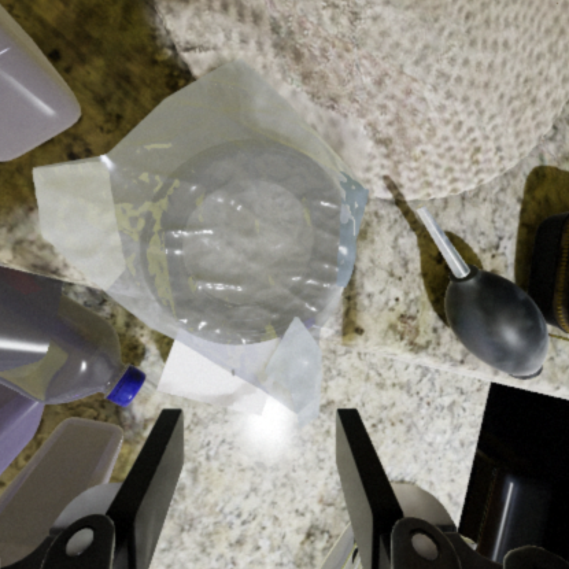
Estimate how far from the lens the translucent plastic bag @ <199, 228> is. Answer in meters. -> Approx. 0.147 meters.
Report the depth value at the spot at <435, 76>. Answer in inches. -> Approx. 7.6 inches.
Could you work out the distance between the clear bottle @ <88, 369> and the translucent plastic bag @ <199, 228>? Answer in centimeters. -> Approx. 16.9 centimeters.
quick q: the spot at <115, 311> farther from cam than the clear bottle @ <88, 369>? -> Yes.
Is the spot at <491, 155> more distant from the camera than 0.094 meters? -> Yes.
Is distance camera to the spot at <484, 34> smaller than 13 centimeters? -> No.
